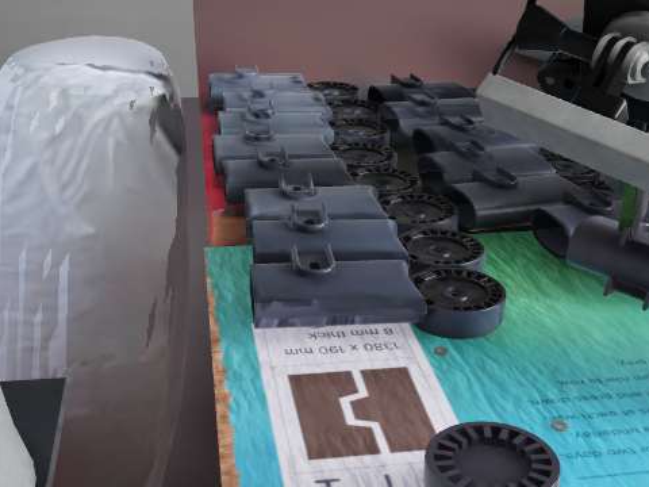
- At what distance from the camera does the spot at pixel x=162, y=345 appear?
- 1174 millimetres
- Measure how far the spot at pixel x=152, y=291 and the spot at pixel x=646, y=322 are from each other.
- 646 millimetres
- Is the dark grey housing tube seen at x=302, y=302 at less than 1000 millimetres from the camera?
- yes
